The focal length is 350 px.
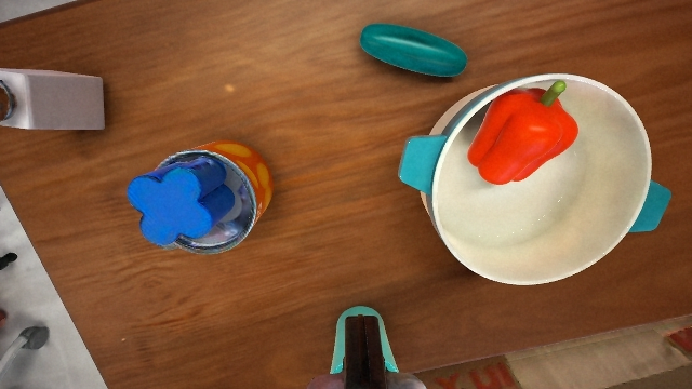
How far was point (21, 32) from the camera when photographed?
0.752ft

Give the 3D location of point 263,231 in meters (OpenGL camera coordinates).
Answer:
(-0.064, -0.029, -0.267)

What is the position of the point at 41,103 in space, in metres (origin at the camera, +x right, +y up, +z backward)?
(-0.169, 0.051, -0.192)

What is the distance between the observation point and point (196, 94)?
0.24 m

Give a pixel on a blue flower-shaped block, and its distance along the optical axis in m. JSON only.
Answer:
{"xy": [181, 200], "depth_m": 0.170}

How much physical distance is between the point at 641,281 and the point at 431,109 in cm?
22.5

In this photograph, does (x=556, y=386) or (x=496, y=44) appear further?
(x=556, y=386)

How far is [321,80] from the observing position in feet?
0.78

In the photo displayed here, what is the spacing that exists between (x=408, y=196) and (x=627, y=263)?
18.7 cm

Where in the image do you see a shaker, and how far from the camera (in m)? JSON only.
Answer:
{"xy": [41, 90], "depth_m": 0.191}

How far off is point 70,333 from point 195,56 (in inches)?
52.56

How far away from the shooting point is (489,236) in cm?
26.6

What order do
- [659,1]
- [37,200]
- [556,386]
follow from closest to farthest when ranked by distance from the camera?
[659,1], [37,200], [556,386]

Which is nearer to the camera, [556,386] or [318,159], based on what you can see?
[318,159]

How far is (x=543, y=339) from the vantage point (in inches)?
11.60

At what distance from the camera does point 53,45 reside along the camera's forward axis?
9.12 inches

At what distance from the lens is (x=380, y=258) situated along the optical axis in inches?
10.78

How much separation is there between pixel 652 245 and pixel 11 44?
1.600 feet

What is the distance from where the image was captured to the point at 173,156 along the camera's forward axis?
0.20m
